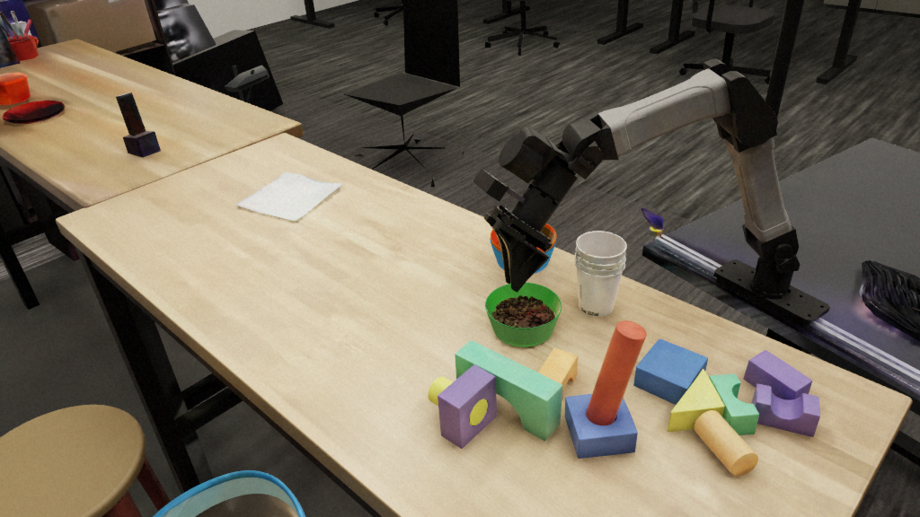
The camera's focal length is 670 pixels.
In the depth comparison of the red cylinder block at (620, 353) and the green bowl at (494, 298), the closer one is the red cylinder block.
The green arch block at (733, 407) has a depth from the camera of eight hundred sixty-nine millimetres.
